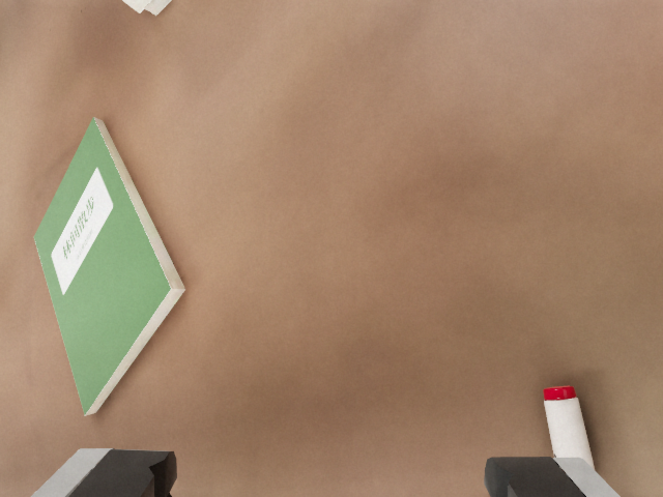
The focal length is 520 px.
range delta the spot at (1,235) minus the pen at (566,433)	46.0 cm
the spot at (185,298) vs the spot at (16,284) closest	The spot at (185,298)
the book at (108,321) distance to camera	46.4 cm
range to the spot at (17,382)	60.0 cm
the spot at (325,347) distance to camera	32.6 cm
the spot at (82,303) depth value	50.0 cm
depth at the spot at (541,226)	25.2 cm
